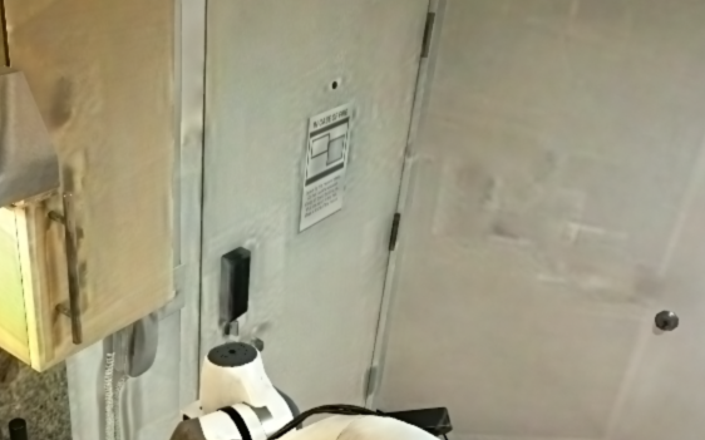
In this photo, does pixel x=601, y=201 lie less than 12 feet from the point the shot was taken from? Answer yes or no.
yes
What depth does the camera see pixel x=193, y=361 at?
approx. 6 feet
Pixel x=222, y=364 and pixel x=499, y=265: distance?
approx. 5 feet
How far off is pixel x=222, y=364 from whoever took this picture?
approx. 3 feet
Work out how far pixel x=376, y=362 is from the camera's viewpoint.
approx. 9 feet
